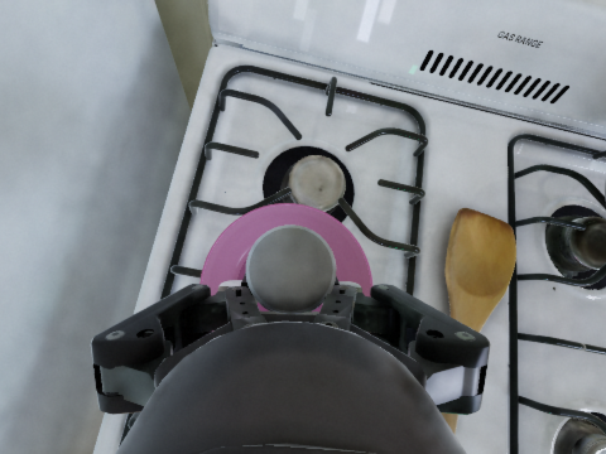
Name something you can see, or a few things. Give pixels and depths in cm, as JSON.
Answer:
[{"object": "wooden spoon", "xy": [465, 271], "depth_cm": 29.0}]

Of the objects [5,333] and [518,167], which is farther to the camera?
[518,167]

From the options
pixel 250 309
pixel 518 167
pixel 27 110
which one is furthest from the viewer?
pixel 518 167

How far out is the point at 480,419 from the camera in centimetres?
27.7

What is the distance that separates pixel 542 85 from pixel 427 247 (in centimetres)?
21.4

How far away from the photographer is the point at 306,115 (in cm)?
34.5

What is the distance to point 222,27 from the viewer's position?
300 millimetres

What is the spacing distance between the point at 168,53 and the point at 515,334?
52.8 cm

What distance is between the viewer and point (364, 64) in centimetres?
32.0

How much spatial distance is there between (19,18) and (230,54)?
0.180m

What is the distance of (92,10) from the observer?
23.9 centimetres

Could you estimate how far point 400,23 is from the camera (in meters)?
0.288

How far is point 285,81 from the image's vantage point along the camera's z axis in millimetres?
331

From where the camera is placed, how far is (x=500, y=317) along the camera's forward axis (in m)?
0.302

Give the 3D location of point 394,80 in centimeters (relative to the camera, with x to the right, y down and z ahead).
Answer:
(10.2, -16.5, 33.6)

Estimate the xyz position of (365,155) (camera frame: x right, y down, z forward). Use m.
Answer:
(0.071, -0.083, 0.346)

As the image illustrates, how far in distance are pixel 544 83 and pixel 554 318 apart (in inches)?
9.98

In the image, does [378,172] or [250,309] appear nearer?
[250,309]
